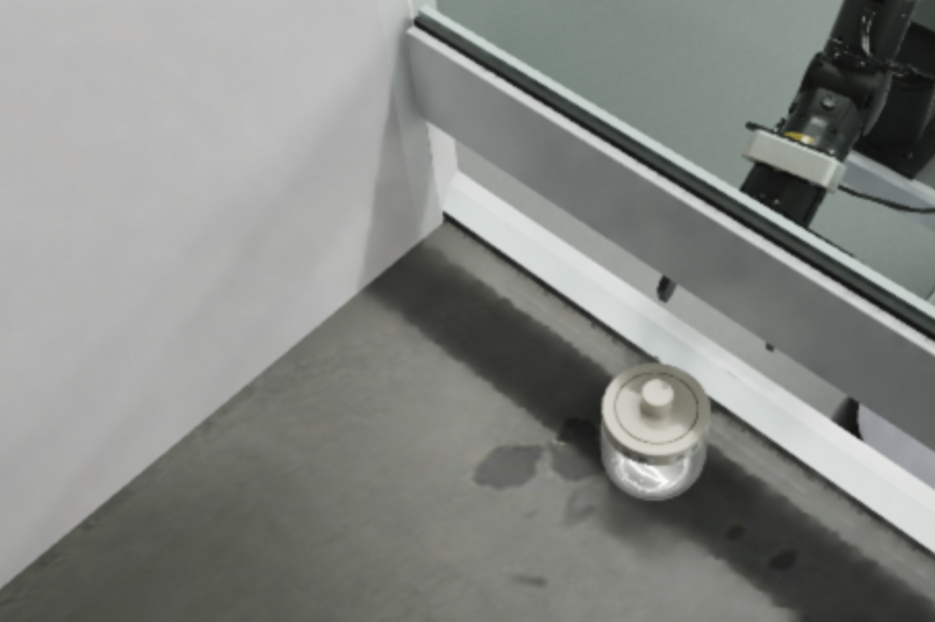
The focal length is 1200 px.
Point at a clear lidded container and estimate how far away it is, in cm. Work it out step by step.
Pixel: (655, 462)
Opposite edges: (655, 362), (655, 500)
Apparent size = 500 - 362 = 138 px
Physical size ≈ 10.3 cm
Distance from the camera = focal length · physical size / apparent size = 1200 · 10.3 / 138 = 89.6 cm
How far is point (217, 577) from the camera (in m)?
0.89
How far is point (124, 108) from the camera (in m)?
0.74
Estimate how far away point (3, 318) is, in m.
0.75
